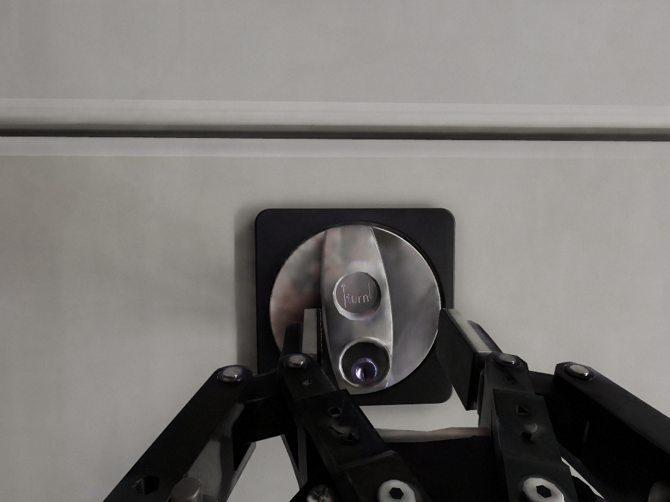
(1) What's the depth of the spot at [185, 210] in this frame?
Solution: 174 mm
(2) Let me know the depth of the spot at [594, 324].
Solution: 190 mm
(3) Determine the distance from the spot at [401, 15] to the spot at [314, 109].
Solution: 55 mm
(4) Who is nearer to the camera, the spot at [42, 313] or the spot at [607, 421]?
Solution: the spot at [607, 421]
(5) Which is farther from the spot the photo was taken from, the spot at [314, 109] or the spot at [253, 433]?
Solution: the spot at [314, 109]
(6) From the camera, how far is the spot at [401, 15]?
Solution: 175 mm
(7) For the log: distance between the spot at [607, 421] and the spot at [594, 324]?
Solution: 101 mm
